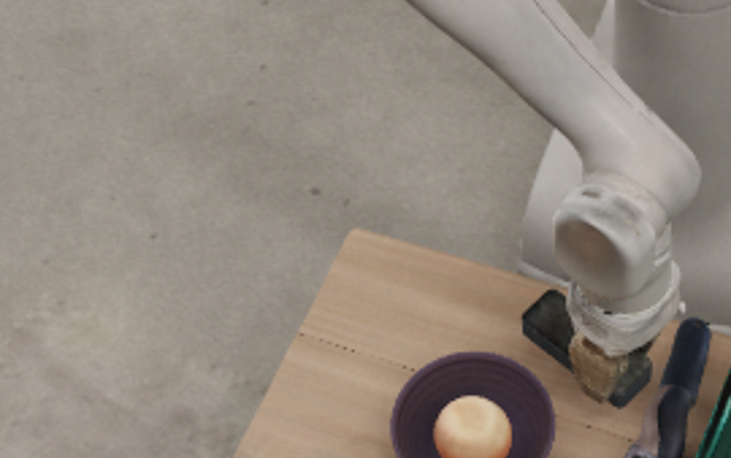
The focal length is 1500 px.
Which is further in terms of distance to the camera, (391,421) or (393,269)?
(393,269)

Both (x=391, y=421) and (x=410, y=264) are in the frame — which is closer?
(x=391, y=421)

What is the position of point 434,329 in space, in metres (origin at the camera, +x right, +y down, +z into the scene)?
(0.072, 0.104, 1.571)

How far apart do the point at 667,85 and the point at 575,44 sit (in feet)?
1.578

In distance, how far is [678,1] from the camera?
1.495m

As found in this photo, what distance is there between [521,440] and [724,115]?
0.436m

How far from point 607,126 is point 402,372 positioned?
469mm

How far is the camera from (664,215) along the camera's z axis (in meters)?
1.183

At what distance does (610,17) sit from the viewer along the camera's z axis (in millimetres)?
2019

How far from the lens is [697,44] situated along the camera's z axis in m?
1.540

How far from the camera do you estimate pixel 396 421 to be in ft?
4.769

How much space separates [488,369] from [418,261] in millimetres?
181

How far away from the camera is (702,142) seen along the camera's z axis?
166.5 cm

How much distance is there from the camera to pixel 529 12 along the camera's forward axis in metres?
1.114

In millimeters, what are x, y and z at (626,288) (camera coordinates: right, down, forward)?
(206, 47, 1196)

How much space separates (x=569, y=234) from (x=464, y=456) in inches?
12.83

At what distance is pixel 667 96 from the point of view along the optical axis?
1.612 metres

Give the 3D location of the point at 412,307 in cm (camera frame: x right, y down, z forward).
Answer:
(5.0, 8.3, 158.9)

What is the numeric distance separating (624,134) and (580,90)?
0.051m

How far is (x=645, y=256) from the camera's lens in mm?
1174
